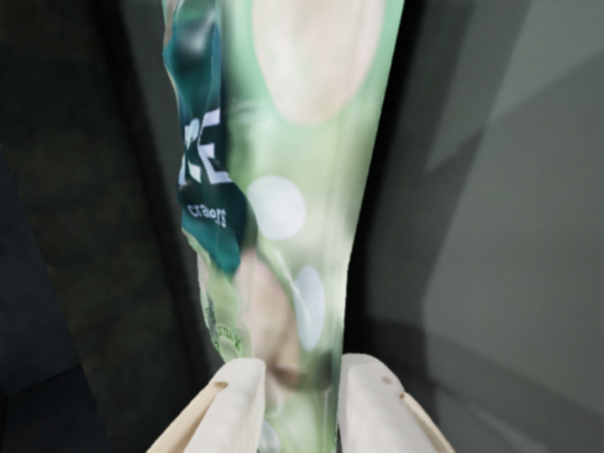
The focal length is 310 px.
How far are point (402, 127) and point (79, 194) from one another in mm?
277

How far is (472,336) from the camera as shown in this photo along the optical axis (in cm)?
8.3

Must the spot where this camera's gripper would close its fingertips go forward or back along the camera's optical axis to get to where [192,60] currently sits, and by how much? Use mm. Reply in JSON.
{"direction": "forward", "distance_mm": 18}

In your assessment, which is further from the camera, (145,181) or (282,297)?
(145,181)

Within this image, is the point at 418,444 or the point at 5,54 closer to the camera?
the point at 418,444

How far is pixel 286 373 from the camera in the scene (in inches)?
3.83

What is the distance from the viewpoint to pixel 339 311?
0.283 feet

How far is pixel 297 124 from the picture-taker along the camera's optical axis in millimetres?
73

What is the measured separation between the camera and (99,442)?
1.448 ft

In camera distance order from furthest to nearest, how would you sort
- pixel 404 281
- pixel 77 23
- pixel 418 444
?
pixel 77 23 > pixel 404 281 > pixel 418 444

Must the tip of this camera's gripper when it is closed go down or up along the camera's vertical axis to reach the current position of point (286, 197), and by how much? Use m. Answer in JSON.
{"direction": "up", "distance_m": 0.056}

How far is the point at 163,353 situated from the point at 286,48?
333mm

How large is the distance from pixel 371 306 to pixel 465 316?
32mm

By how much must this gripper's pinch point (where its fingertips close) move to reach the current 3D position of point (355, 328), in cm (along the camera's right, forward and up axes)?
(2.1, 1.7, 0.9)

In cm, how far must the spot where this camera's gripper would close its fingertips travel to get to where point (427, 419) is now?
4.2

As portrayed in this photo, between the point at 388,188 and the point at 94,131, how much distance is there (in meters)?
0.27

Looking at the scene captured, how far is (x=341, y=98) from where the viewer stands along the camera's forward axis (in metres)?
0.07

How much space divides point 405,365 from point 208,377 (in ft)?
0.82

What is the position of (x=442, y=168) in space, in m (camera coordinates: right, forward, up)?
(0.035, 0.077, 0.015)

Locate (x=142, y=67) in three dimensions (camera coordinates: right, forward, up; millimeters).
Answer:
(-110, 211, 110)

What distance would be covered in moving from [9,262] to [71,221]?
450mm

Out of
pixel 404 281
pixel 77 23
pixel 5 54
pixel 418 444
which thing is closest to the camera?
pixel 418 444

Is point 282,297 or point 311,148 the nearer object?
point 311,148

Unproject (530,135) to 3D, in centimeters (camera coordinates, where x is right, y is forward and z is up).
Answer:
(4.6, 6.2, 1.8)

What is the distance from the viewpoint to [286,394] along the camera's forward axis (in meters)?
0.10

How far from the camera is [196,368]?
0.32m

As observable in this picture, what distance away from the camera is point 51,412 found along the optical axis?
511mm
